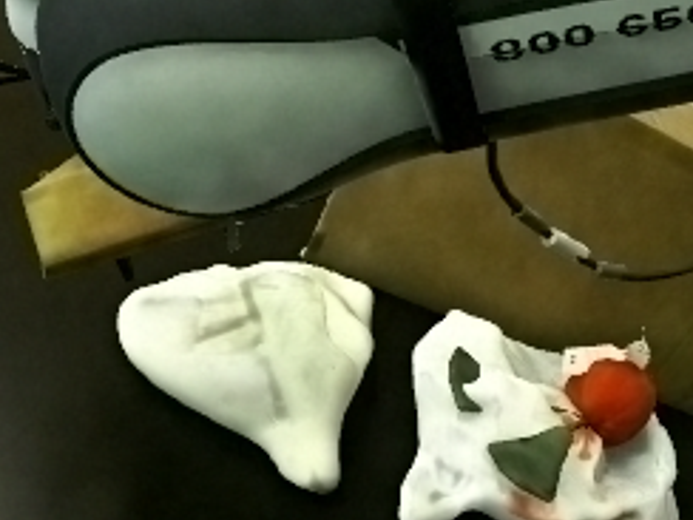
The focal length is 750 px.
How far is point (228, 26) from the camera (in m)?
0.16
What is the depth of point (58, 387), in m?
0.49
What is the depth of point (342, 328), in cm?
59.2
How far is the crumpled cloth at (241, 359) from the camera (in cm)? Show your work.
True size: about 17.9 cm
Edge pixels: (119, 328), (354, 389)
Apparent size = sqrt((354 - 119)^2 + (389 - 328)^2) = 243 px
Depth = focal length * true size / apparent size = 750 * 17.9 / 243 = 55.2 cm
